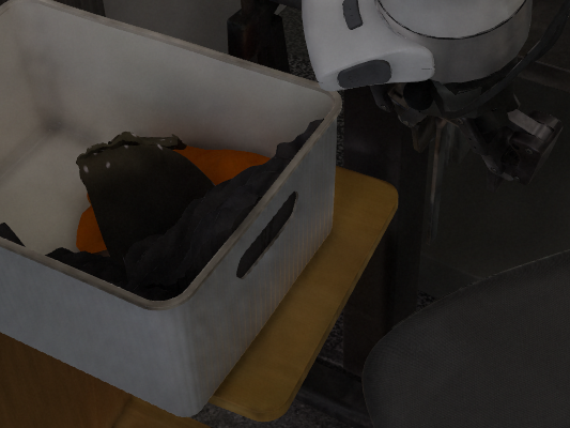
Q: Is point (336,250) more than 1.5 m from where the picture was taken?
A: no
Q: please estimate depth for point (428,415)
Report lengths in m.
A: 0.87
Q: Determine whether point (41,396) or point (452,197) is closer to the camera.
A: point (41,396)
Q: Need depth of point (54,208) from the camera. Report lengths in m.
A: 1.14
